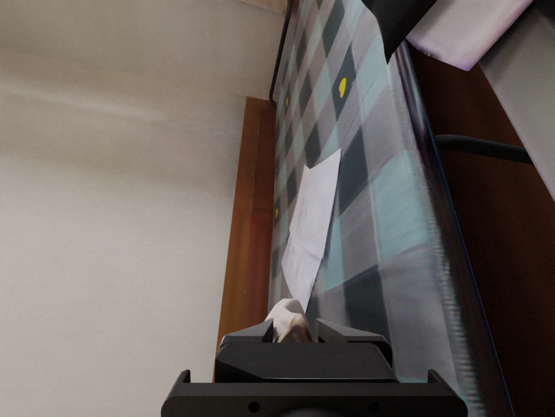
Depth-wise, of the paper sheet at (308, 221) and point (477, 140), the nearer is point (477, 140).
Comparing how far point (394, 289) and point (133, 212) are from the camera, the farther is point (133, 212).
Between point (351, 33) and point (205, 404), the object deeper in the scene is point (351, 33).
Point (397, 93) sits 0.329 m from the camera.
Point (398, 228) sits 0.268 m from the camera.
